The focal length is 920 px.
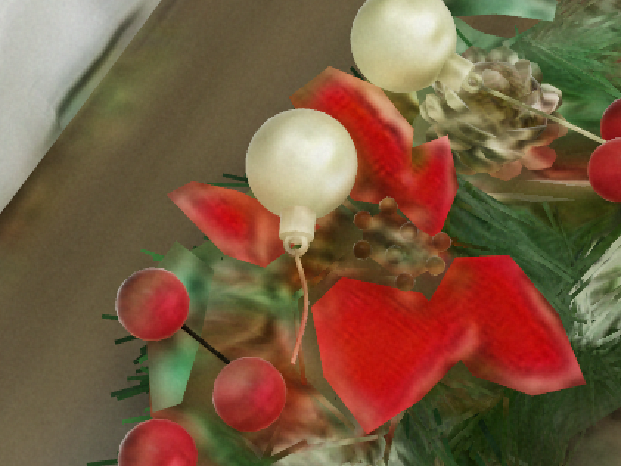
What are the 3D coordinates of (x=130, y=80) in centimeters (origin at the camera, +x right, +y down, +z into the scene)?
(-6.1, -5.2, 31.6)

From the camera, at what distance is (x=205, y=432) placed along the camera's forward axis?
0.578ft

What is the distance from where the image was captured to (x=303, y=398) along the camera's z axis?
17.8 centimetres

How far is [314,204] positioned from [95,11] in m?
0.188

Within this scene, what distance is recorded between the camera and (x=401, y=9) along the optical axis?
19.9cm

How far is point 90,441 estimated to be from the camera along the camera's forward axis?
248 millimetres

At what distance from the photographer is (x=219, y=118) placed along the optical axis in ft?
1.003

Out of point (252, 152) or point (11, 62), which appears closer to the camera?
point (252, 152)

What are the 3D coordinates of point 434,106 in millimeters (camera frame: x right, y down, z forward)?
(31, -31, 229)

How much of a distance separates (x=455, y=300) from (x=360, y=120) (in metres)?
0.046

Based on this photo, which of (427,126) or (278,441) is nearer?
(278,441)

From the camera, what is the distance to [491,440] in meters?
0.199

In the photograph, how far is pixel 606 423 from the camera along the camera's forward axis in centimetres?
24.4

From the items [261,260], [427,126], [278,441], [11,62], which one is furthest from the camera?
[11,62]

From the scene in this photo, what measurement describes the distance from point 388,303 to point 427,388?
0.019m

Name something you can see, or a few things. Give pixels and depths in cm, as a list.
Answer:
- berry (615, 158): 19.0 cm
- red flower (379, 323): 18.2 cm

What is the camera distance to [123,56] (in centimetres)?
32.2

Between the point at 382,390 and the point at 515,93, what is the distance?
87 mm
